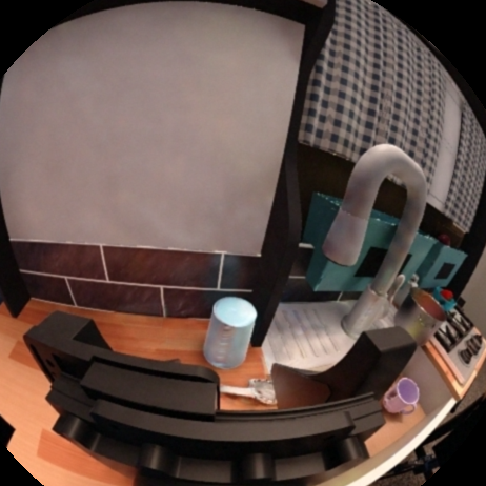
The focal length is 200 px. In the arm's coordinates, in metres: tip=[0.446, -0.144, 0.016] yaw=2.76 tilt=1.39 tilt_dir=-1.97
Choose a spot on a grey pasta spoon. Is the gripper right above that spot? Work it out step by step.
Grey pasta spoon: at (258, 391)
Where the gripper would land: (221, 384)
Gap right in the picture ≈ 0.036 m
Gap up in the picture ≈ -0.002 m
Picture right, in the arm's axes = (cos(yaw), sin(yaw)) = (cos(2.76), sin(2.76)) = (-0.928, 0.372)
Picture up, in the arm's axes = (-sin(yaw), cos(yaw)) = (-0.372, -0.928)
Move = gap right × picture right + gap up × picture up = 0.036 × (-0.928, 0.372) + (-0.002) × (-0.372, -0.928) = (-0.033, 0.015) m
Target = tip + move = (0.446, -0.144) + (-0.033, 0.015) = (0.413, -0.129) m
Distance to move = √((-0.033)² + 0.015²) = 0.036 m
Lined up (within 0.02 m)? 0.036 ≥ 0.02, so no
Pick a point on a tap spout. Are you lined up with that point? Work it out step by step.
Tap spout: at (348, 226)
Where the gripper would land: (221, 384)
Gap right in the picture ≈ 0.079 m
Gap up in the picture ≈ 0.054 m
Picture right, in the arm's axes = (cos(yaw), sin(yaw)) = (cos(2.76), sin(2.76)) = (-0.928, 0.372)
Picture up, in the arm's axes = (-sin(yaw), cos(yaw)) = (-0.372, -0.928)
Move = gap right × picture right + gap up × picture up = 0.079 × (-0.928, 0.372) + 0.054 × (-0.372, -0.928) = (-0.093, -0.021) m
Target = tip + move = (0.446, -0.144) + (-0.093, -0.021) = (0.353, -0.165) m
Distance to move = √((-0.093)² + (-0.021)²) = 0.095 m
Lined up (within 0.02 m)? 0.095 ≥ 0.02, so no
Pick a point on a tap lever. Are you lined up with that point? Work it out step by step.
Tap lever: at (392, 290)
Where the gripper would land: (221, 384)
Gap right in the picture ≈ 0.238 m
Gap up in the picture ≈ 0.100 m
Picture right, in the arm's axes = (cos(yaw), sin(yaw)) = (cos(2.76), sin(2.76)) = (-0.928, 0.372)
Picture up, in the arm's axes = (-sin(yaw), cos(yaw)) = (-0.372, -0.928)
Move = gap right × picture right + gap up × picture up = 0.238 × (-0.928, 0.372) + 0.100 × (-0.372, -0.928) = (-0.258, -0.004) m
Target = tip + move = (0.446, -0.144) + (-0.258, -0.004) = (0.188, -0.148) m
Distance to move = √((-0.258)² + (-0.004)²) = 0.258 m
Lined up (within 0.02 m)? 0.258 ≥ 0.02, so no
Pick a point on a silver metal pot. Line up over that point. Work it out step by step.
Silver metal pot: at (412, 316)
Where the gripper would land: (221, 384)
Gap right in the picture ≈ 0.295 m
Gap up in the picture ≈ 0.073 m
Picture right, in the arm's axes = (cos(yaw), sin(yaw)) = (cos(2.76), sin(2.76)) = (-0.928, 0.372)
Picture up, in the arm's axes = (-sin(yaw), cos(yaw)) = (-0.372, -0.928)
Move = gap right × picture right + gap up × picture up = 0.295 × (-0.928, 0.372) + 0.073 × (-0.372, -0.928) = (-0.301, 0.042) m
Target = tip + move = (0.446, -0.144) + (-0.301, 0.042) = (0.145, -0.102) m
Distance to move = √((-0.301)² + 0.042²) = 0.304 m
Lined up to begin with (within 0.02 m)? 0.304 ≥ 0.02, so no
